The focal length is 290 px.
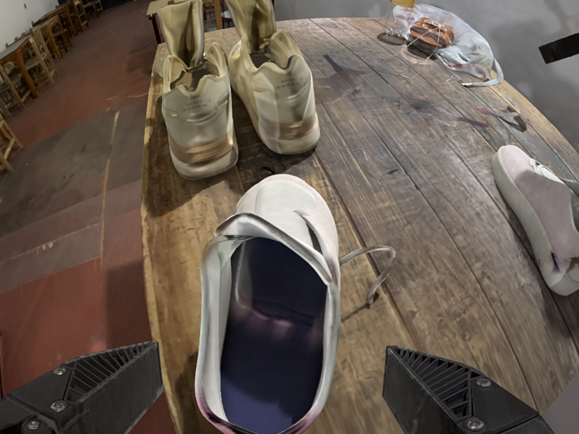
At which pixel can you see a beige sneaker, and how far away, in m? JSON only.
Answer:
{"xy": [197, 89], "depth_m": 0.269}

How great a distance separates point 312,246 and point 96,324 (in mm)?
1293

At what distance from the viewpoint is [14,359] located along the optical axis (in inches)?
34.23

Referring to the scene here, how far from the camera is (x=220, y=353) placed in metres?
0.204

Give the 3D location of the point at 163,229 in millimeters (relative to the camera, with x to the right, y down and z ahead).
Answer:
(-143, 14, 308)

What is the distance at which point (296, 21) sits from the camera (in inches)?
26.28

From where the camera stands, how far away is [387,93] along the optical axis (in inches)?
18.28

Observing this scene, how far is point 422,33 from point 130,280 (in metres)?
1.427

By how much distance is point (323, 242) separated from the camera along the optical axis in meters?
0.195

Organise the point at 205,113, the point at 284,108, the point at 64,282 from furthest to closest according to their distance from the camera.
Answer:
the point at 64,282 > the point at 284,108 > the point at 205,113

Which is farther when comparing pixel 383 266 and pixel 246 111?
pixel 246 111

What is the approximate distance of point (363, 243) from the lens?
0.302 m

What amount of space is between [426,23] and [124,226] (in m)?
1.510

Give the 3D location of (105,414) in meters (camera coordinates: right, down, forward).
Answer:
(-0.059, 0.063, 0.064)

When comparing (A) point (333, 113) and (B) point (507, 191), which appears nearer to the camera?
(B) point (507, 191)

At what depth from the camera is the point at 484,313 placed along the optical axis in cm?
25.3

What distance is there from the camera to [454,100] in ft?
1.546

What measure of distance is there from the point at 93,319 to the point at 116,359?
1.321m
